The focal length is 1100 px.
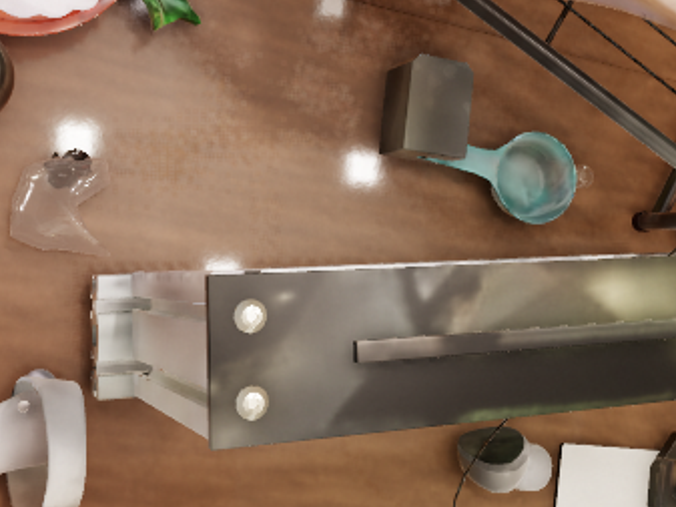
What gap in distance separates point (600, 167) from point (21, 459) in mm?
484

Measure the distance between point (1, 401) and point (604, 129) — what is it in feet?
1.629

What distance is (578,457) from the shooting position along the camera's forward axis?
86.5 centimetres

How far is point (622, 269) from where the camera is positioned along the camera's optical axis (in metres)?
0.579

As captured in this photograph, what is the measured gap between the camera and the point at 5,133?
73.8 centimetres

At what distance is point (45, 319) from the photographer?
2.447 ft

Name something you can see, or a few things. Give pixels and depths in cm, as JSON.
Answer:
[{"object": "white controller", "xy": [49, 407], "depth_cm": 66.9}]

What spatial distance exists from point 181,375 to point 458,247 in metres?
0.317

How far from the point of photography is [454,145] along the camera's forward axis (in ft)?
2.570

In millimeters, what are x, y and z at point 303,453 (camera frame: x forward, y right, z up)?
(801, -23, -141)

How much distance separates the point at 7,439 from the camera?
2.284 ft

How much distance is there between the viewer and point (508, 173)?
33.53 inches

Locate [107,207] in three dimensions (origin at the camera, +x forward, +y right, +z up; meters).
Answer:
(0.758, -0.154, 0.032)

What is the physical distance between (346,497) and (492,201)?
246mm

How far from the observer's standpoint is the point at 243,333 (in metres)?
0.513
